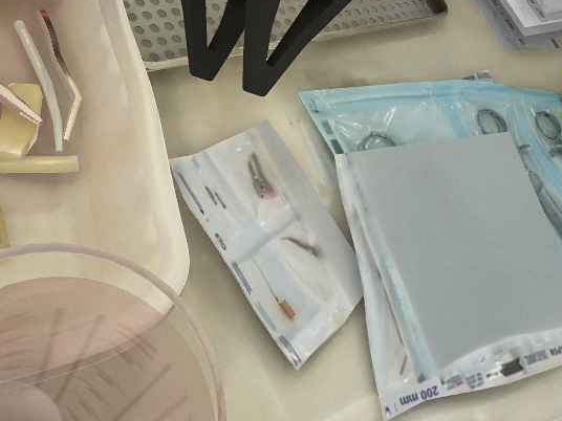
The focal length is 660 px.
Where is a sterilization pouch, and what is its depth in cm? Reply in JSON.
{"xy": [467, 231], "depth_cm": 42.9}
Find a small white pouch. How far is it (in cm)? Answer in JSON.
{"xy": [238, 211], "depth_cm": 35.8}
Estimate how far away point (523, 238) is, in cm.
44.7
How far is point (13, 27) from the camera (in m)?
0.342
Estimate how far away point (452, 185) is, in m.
0.439
